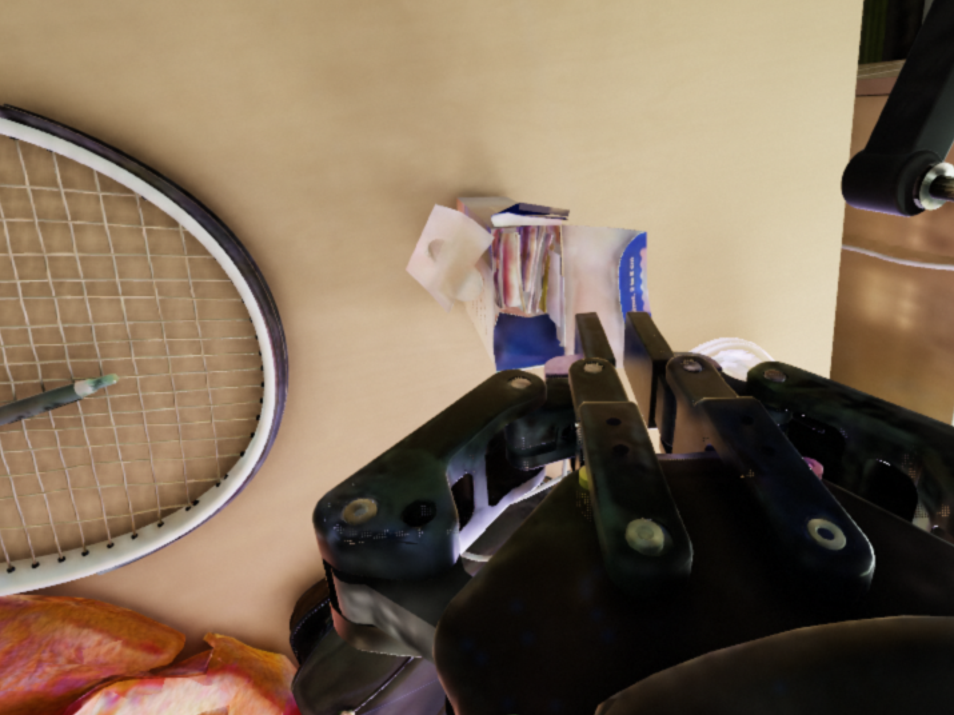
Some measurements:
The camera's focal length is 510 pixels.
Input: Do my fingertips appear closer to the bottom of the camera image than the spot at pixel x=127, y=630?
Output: No.
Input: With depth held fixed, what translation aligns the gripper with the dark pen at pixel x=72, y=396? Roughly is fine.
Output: 11 inches left, 3 inches down.
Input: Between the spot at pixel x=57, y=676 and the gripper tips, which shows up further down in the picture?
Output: The spot at pixel x=57, y=676.
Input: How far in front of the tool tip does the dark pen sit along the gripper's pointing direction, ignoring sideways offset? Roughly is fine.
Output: 3 inches.
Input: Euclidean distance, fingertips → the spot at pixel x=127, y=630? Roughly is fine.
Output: 15 inches.
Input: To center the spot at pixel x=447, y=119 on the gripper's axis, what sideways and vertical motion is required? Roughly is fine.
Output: 3 inches left, 3 inches up.
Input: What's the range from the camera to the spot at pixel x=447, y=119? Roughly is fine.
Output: 12 inches.
